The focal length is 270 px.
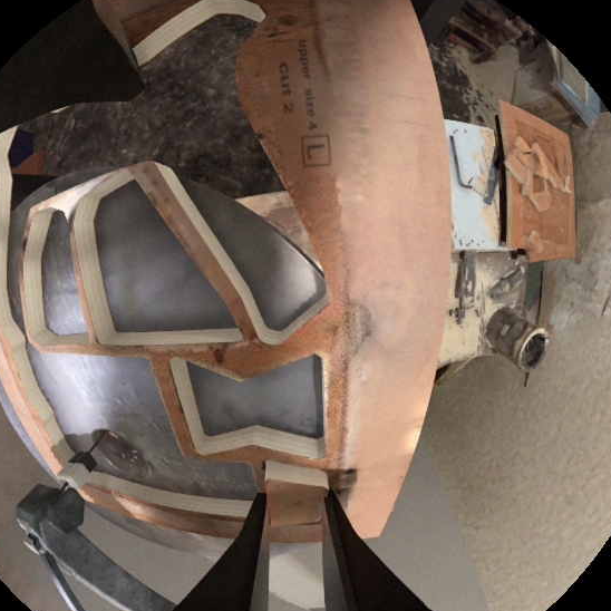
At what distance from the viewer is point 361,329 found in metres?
0.081

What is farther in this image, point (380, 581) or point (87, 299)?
point (87, 299)

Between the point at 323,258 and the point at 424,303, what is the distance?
35 millimetres

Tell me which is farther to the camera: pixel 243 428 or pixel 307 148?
pixel 243 428

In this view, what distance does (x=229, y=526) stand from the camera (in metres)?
0.116

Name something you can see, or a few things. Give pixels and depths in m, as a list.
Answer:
- wooden frame panel (323, 112): 0.063 m
- wooden board (529, 219): 0.389 m

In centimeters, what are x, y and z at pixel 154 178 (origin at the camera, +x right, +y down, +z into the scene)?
(-4.6, -4.0, 6.6)

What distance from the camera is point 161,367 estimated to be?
8.4cm

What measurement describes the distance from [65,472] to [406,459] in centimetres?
17.8

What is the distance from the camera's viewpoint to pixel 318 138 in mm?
65

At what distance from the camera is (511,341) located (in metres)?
0.466

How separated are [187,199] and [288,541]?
7.59 inches

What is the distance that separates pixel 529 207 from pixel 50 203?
26.02 inches

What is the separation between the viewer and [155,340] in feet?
0.278

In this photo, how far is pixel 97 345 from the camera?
0.266 ft

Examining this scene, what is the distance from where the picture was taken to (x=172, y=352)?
0.270ft

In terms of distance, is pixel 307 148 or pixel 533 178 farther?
pixel 533 178

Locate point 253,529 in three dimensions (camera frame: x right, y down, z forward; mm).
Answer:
(-18, 83, 73)
